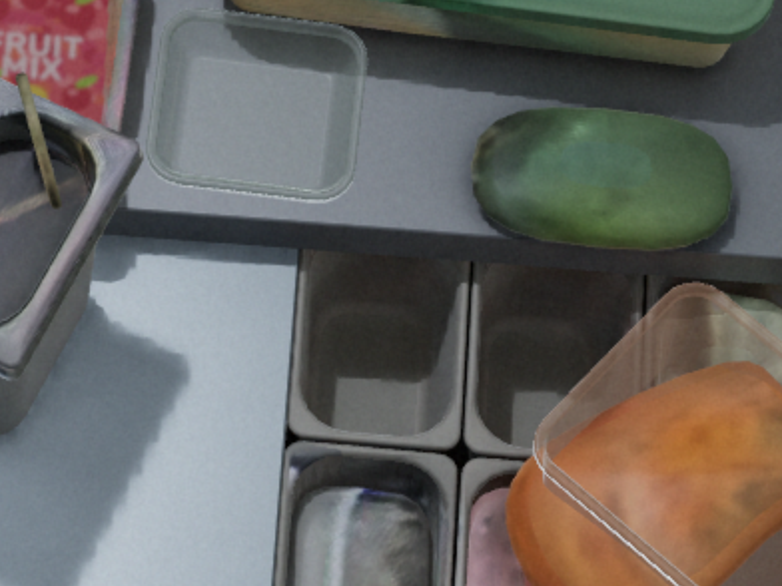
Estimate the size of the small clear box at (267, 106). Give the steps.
Physical size ≈ 13.0 cm
Endpoints: (153, 92), (360, 118)
Apparent size = √((360 - 153)² + (118 - 92)²) = 209 px
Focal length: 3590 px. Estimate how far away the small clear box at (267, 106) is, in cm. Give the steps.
Distance from the camera = focal length × physical size / apparent size = 3590 × 13.0 / 209 = 223.3 cm
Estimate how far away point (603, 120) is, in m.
2.24
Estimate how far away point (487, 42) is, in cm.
229.0
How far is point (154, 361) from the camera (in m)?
2.24
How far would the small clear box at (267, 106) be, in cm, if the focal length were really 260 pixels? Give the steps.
Distance from the camera = focal length × physical size / apparent size = 260 × 13.0 / 209 = 16.2 cm
